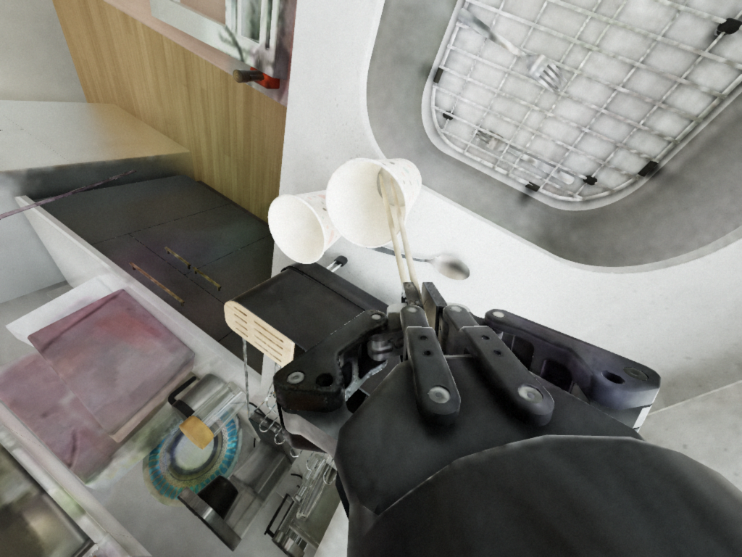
Compared with the fingertips, the paper cup seen at 299,220 sits off to the side by thirteen centimetres left.
The lateral shift required before the jaws line up with the fork seen at 531,62 is twenty-one centimetres right.
The axial distance from the jaws to the paper cup seen at 299,220 is twenty-two centimetres.
To be level with the fork seen at 531,62, the gripper must still advance thirty-one centimetres.
